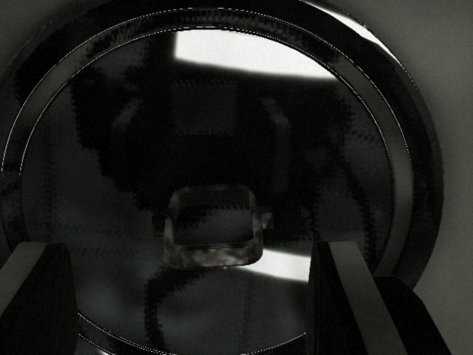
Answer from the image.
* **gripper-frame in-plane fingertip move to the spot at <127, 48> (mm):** 13 left, 33 up
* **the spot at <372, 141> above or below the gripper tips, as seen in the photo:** above
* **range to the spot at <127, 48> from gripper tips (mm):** 45
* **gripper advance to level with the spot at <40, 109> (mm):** 26
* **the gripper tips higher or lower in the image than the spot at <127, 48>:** lower
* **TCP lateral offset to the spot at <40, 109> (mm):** 31 left
